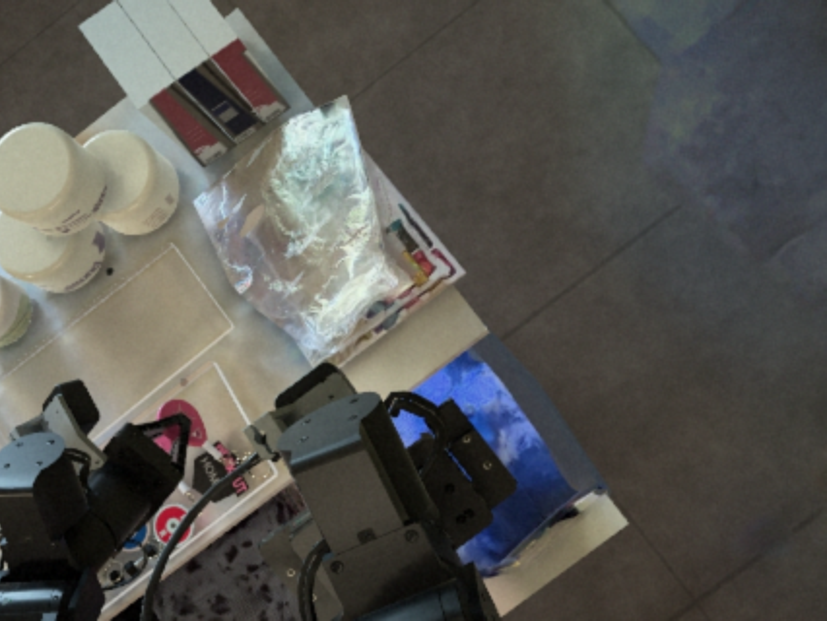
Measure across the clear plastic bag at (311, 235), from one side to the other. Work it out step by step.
Actual span ≈ 15.7 cm
Edges: (227, 274), (376, 206)
Span in the image = √((376 − 227)² + (274 − 206)²) = 164 px
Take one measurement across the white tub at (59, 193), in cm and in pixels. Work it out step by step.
Actual span ≈ 8.6 cm
Edges: (25, 223), (68, 136)
Span in the image = √((68 − 25)² + (223 − 136)²) = 97 px
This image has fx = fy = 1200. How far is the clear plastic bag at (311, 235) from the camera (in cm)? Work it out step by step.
Distance = focal length × actual span / span in the image = 1200 × 15.7 / 164 = 114.9 cm
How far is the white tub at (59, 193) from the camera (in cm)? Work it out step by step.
Distance = focal length × actual span / span in the image = 1200 × 8.6 / 97 = 106.4 cm
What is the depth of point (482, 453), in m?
0.70
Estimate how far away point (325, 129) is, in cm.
114.3
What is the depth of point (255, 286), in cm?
113.0
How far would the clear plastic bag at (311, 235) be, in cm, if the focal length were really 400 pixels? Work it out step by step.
Distance = focal length × actual span / span in the image = 400 × 15.7 / 164 = 38.3 cm
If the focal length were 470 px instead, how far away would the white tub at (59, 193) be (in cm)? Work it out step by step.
Distance = focal length × actual span / span in the image = 470 × 8.6 / 97 = 41.7 cm
